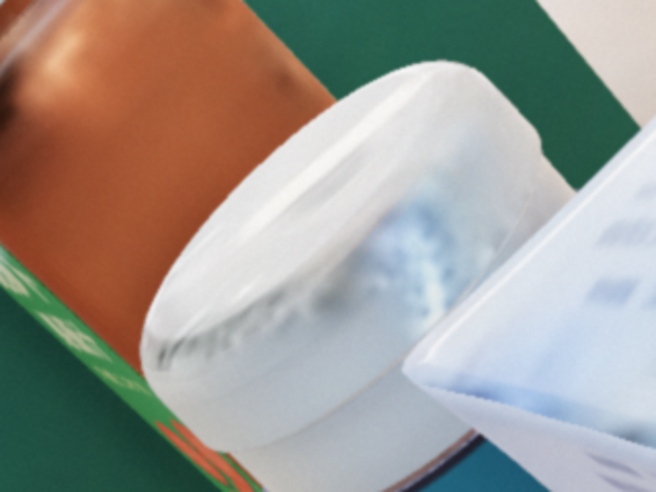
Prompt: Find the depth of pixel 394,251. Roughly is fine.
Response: 25 cm

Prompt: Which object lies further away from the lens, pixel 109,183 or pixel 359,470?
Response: Pixel 109,183

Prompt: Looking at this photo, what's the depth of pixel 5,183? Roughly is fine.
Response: 30 cm

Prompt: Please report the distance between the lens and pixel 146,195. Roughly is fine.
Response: 31 cm

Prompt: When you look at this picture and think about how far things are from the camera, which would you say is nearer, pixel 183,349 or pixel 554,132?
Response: Pixel 183,349

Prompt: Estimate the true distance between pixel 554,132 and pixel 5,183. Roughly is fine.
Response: 14 cm

